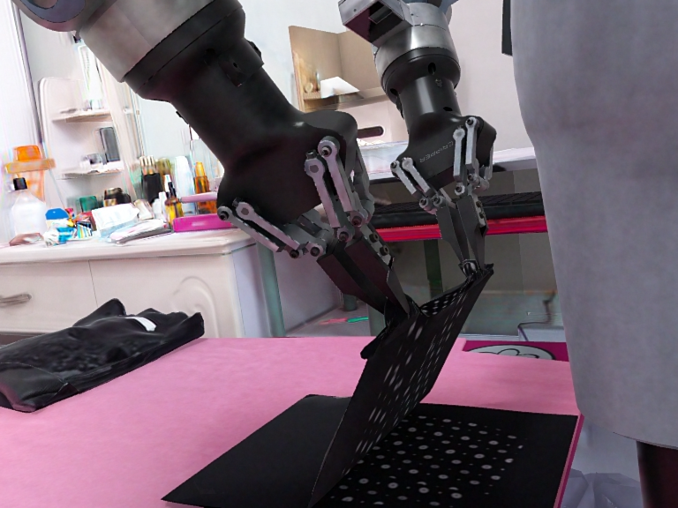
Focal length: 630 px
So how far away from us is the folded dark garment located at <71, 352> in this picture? ~83.5 cm
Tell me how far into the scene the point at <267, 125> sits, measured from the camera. ~31.7 cm
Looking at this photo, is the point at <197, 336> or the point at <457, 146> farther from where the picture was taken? the point at <197, 336>
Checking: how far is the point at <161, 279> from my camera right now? ~117.3 cm
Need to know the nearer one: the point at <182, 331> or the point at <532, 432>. the point at <532, 432>
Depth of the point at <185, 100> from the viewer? ~31.2 cm
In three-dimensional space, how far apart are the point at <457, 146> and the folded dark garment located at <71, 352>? ~59.4 cm
